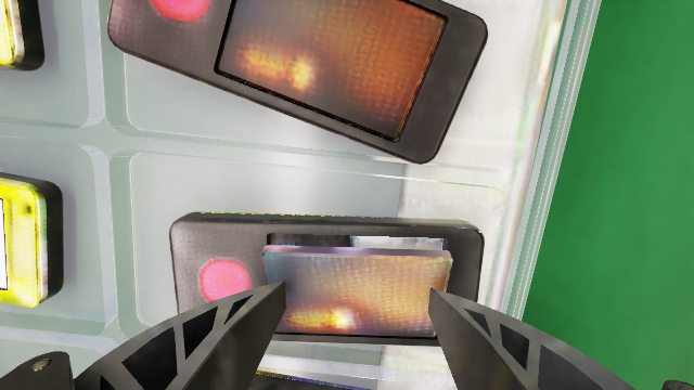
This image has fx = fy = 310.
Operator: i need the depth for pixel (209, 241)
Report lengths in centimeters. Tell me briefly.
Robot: Pixel (209, 241) sits about 12.4 centimetres away.
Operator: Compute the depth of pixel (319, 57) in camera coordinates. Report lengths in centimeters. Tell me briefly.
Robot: 10.8 centimetres or so.
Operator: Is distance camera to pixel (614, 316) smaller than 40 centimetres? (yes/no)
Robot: yes
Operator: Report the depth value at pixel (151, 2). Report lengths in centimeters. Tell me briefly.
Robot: Around 10.6 centimetres.
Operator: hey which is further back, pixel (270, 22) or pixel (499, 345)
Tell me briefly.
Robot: Farther: pixel (270, 22)
